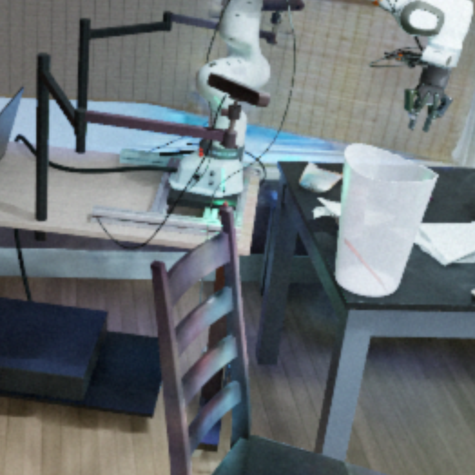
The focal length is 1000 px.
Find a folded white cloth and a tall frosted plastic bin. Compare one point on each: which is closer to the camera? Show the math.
Folded white cloth: at (454, 240), depth ≈ 277.6 cm
Tall frosted plastic bin: at (397, 198), depth ≈ 236.8 cm
Comparison: 236.8 < 277.6
Closer to the camera: tall frosted plastic bin
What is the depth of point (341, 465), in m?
2.421
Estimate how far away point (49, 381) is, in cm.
316.0
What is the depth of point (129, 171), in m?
3.018
